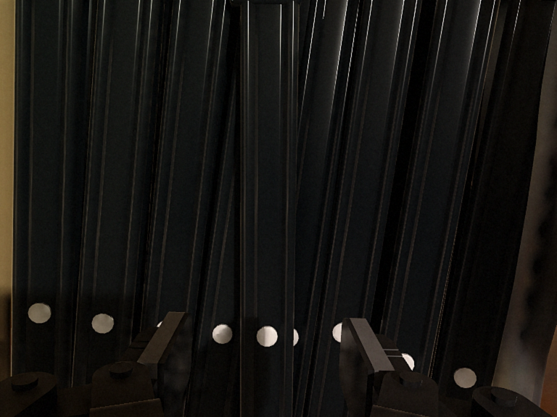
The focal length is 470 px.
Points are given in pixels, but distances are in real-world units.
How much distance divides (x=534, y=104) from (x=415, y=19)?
0.218ft

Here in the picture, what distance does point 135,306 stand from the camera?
0.254 m

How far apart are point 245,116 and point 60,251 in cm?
10.9

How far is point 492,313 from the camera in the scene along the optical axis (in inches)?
8.97

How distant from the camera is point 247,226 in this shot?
0.743 feet

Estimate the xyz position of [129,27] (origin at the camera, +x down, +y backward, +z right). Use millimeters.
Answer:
(-83, -216, -68)

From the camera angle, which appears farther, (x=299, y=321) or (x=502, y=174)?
(x=299, y=321)

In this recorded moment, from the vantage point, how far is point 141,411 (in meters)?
0.082

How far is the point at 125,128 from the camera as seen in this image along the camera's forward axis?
223 mm

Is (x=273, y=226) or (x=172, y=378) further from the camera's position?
(x=273, y=226)

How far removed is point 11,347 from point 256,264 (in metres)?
0.134

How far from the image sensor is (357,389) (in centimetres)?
12.4

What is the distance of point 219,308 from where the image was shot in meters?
0.244

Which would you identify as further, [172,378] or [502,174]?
[502,174]

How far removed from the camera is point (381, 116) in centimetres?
22.9

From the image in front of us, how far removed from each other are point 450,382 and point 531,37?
0.168 metres

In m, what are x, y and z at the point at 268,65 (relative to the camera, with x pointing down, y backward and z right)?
(-0.066, -0.218, -0.005)
